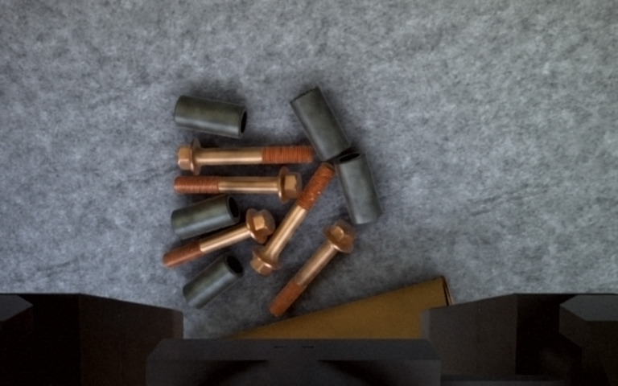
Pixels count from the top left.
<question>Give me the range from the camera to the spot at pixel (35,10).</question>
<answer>29.1 cm</answer>
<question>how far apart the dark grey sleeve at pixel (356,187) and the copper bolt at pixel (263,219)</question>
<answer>5.5 cm</answer>
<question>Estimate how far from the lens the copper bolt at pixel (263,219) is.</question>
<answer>29.3 cm</answer>
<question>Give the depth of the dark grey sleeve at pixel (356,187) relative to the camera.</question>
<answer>27.9 cm</answer>
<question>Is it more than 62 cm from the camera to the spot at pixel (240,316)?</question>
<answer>no</answer>
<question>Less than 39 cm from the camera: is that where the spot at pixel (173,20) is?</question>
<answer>yes</answer>
